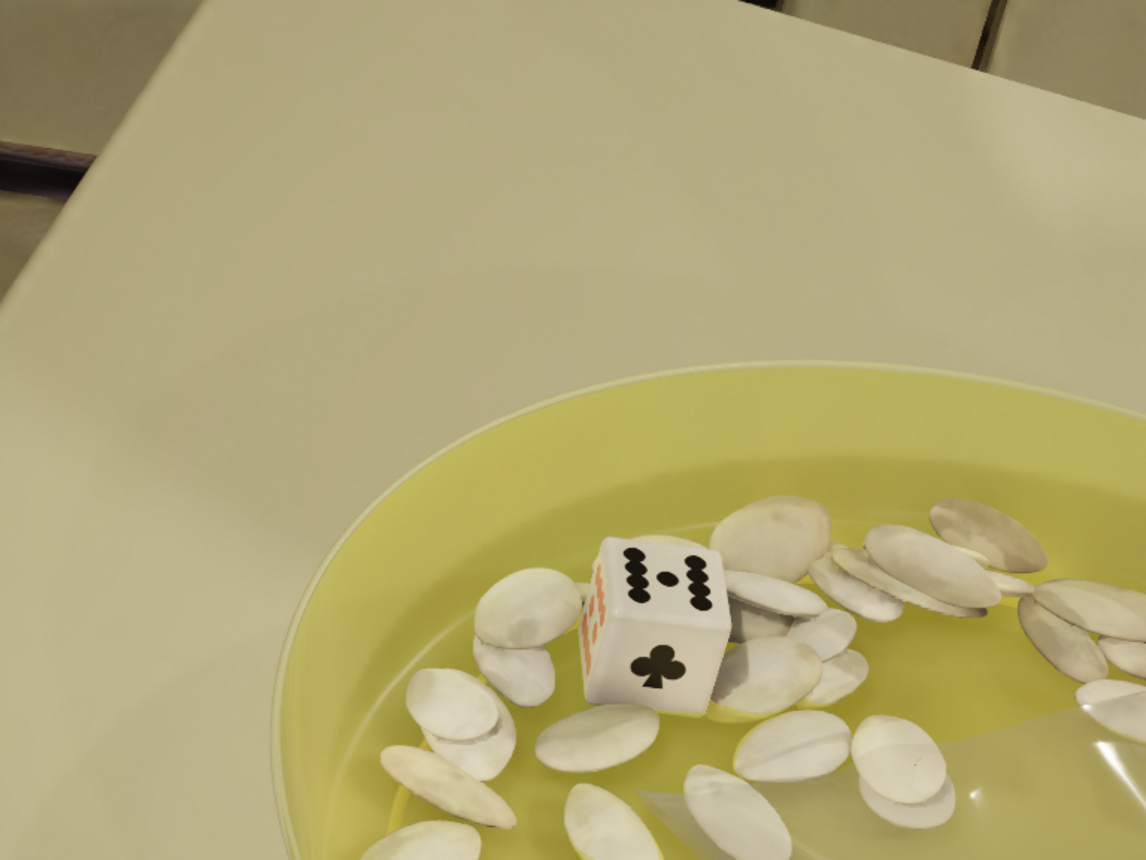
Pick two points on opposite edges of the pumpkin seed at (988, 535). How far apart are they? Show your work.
Real size ≈ 1.7 cm
Edges: (933, 504), (1044, 567)
Size in the image = √((1044 − 933)² + (567 − 504)²) = 128 px
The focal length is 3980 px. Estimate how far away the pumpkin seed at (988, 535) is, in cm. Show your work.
Distance from the camera = focal length × real size / size in the image = 3980 × 1.7 / 128 = 52.9 cm
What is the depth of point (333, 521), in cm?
52.4
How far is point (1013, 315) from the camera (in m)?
0.601
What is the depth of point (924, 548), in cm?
52.9
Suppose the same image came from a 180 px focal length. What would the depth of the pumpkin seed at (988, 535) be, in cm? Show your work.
Distance from the camera = focal length × real size / size in the image = 180 × 1.7 / 128 = 2.4 cm
